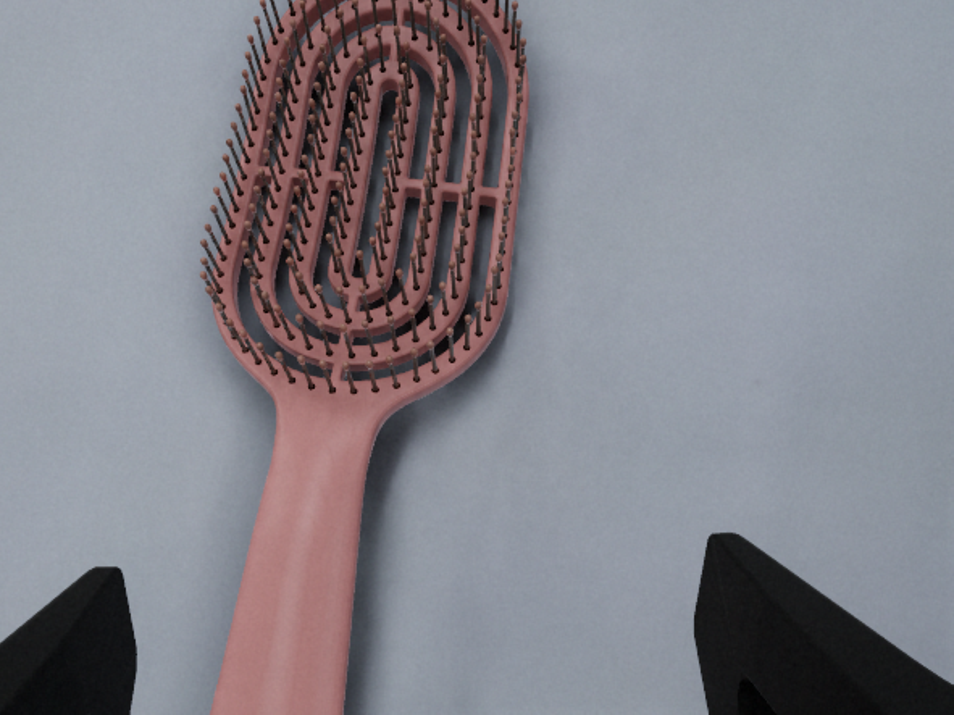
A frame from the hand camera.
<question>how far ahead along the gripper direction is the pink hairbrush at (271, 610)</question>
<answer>Around 68 millimetres</answer>
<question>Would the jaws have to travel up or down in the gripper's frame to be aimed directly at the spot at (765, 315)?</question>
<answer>Down</answer>
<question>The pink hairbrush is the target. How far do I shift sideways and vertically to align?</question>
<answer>Left by 28 millimetres, down by 70 millimetres</answer>
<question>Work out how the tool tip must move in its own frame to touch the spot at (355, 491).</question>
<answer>Left by 12 millimetres, down by 56 millimetres, forward by 88 millimetres</answer>
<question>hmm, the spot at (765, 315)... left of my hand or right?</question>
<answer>Right</answer>
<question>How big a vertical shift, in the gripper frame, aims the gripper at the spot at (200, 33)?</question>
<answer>Up by 7 millimetres</answer>
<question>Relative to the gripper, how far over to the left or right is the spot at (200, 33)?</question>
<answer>Left by 56 millimetres</answer>
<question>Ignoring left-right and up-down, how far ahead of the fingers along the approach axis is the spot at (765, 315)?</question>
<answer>Around 134 millimetres</answer>
